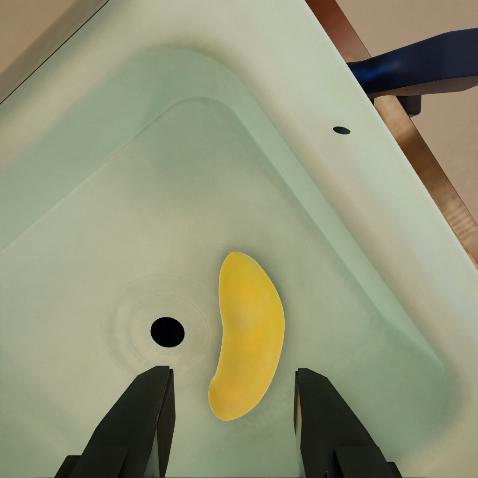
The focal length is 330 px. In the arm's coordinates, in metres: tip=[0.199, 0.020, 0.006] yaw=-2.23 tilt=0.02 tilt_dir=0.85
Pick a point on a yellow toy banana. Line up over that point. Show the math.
Yellow toy banana: at (258, 315)
Spot straight below the gripper: (236, 357)
Error right in the image ≈ 0.010 m
Error up in the image ≈ 0.020 m
Image right, in the arm's axes = (cos(yaw), sin(yaw)) = (cos(-2.23), sin(-2.23)) = (-0.612, -0.790)
Image up, in the arm's axes = (-sin(yaw), cos(yaw)) = (0.790, -0.612)
Move = error right · image right + error up · image up = 0.010 · (-0.612, -0.790) + 0.020 · (0.790, -0.612) = (0.010, -0.020) m
Goal = tip + move = (0.199, 0.020) + (0.010, -0.020) = (0.209, 0.000) m
Distance to move = √(0.010² + (-0.020)²) = 0.022 m
Lined up already (within 0.02 m)? 0.022 ≥ 0.02, so no
